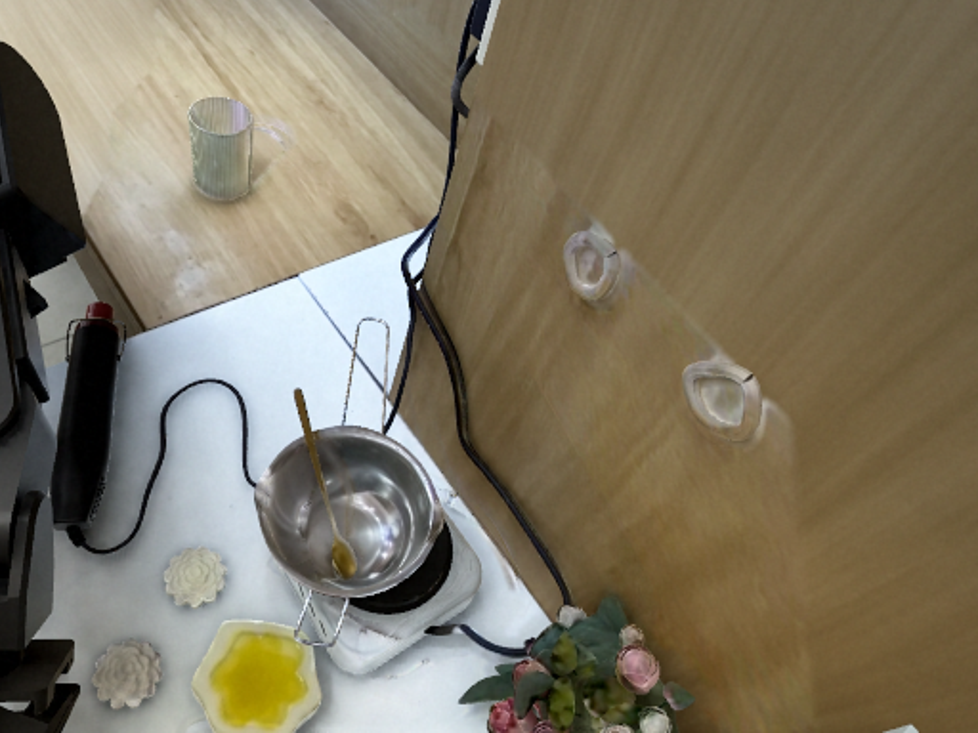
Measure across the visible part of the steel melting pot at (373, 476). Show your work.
Real size ≈ 12.3 cm
Edges: (256, 509), (417, 461)
Size in the image = sqrt((417 - 256)^2 + (509 - 461)^2) = 168 px
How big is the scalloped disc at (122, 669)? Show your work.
Real size ≈ 4.4 cm
Edges: (107, 654), (149, 696)
Size in the image = sqrt((149 - 107)^2 + (696 - 654)^2) = 59 px
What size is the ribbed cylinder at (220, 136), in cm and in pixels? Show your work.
Real size ≈ 11.0 cm
Edges: (220, 97), (220, 198)
Size in the image = 198 - 97 = 101 px
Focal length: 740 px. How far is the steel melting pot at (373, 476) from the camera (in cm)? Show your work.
Depth = focal length * real size / size in the image = 740 * 12.3 / 168 = 54.2 cm
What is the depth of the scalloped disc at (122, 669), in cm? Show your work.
Depth = focal length * real size / size in the image = 740 * 4.4 / 59 = 55.2 cm
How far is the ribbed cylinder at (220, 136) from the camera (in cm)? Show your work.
Depth = focal length * real size / size in the image = 740 * 11.0 / 101 = 80.6 cm
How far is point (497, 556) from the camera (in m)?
0.649
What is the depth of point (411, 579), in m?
0.558
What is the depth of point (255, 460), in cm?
66.7
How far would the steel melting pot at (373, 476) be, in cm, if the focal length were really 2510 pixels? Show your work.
Depth = focal length * real size / size in the image = 2510 * 12.3 / 168 = 183.8 cm
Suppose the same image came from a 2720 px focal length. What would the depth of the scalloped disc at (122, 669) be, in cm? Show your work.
Depth = focal length * real size / size in the image = 2720 * 4.4 / 59 = 202.8 cm
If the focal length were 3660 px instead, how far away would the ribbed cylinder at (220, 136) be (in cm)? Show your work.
Depth = focal length * real size / size in the image = 3660 * 11.0 / 101 = 398.6 cm
